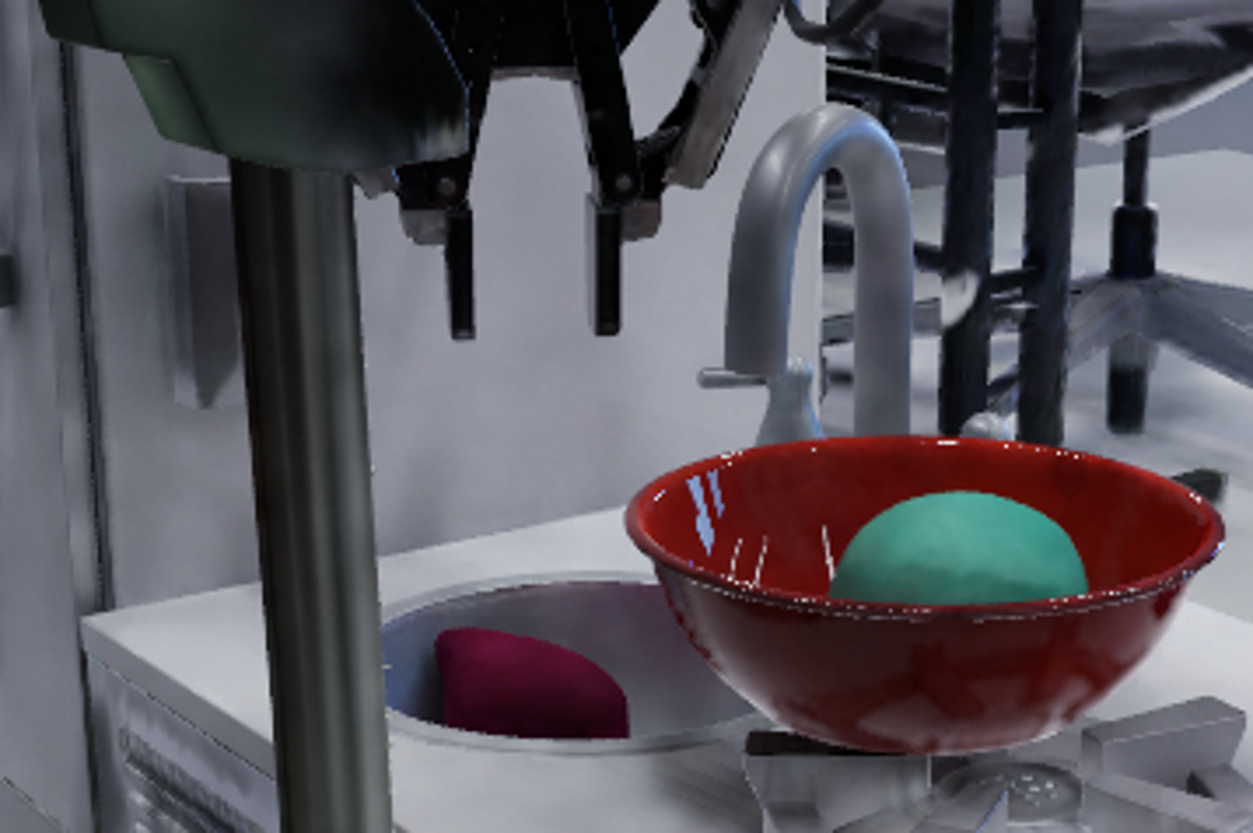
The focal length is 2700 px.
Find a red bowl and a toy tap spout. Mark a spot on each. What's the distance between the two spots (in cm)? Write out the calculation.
Red bowl: pixel (722, 544), depth ≈ 75.7 cm
Toy tap spout: pixel (848, 131), depth ≈ 82.1 cm
Offset across the image ≈ 13.0 cm
Depth offset = 82.1 − 75.7 = 6.4 cm
Straight-line distance = √(offset across the image² + depth offset²) = √(13.0² + 6.4²) = 14.5 cm
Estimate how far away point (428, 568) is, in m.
0.910
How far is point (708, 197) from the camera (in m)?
0.974
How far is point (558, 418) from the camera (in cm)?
95.6
